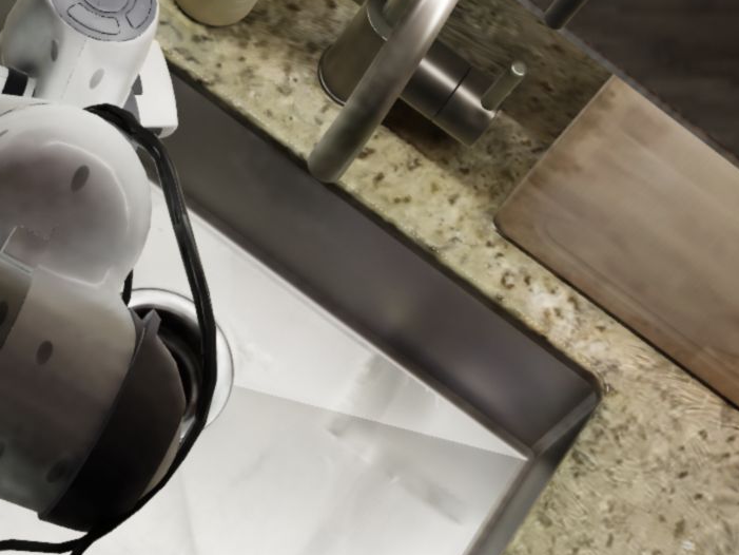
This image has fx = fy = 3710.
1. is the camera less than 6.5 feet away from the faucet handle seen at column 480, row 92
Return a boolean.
false
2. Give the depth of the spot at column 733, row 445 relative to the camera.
8.4 feet
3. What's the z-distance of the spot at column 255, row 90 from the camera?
8.3 feet
